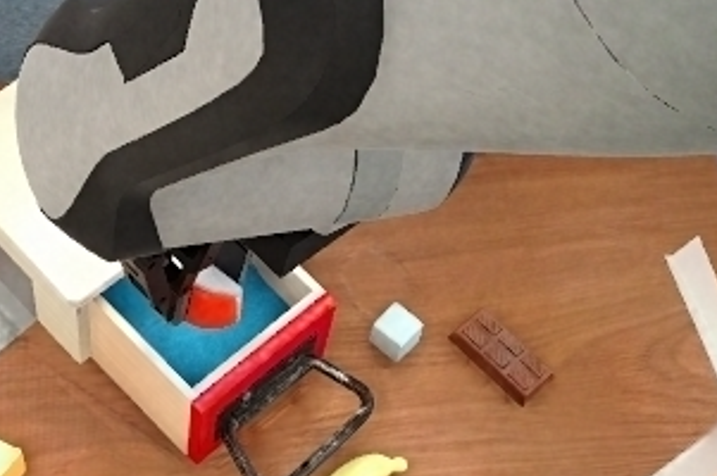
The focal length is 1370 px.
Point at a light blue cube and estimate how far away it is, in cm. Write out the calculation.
Location: (398, 334)
Edge pixels: (379, 349), (411, 316)
Apparent span = √((411 - 379)² + (349 - 316)²) = 46 px
Real span ≈ 3.1 cm
Distance = focal length · real span / apparent span = 1370 · 3.1 / 46 = 92.3 cm
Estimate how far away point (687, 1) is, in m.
0.253
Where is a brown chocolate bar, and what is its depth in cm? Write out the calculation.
Location: (506, 353)
Edge pixels: (464, 321), (540, 392)
Apparent span = √((540 - 464)² + (392 - 321)²) = 104 px
Real span ≈ 6.8 cm
Distance = focal length · real span / apparent span = 1370 · 6.8 / 104 = 89.6 cm
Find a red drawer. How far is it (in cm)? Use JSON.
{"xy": [256, 370], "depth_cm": 81.4}
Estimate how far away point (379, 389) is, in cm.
90.6
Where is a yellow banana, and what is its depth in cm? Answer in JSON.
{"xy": [358, 474], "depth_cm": 85.6}
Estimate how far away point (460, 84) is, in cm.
31.8
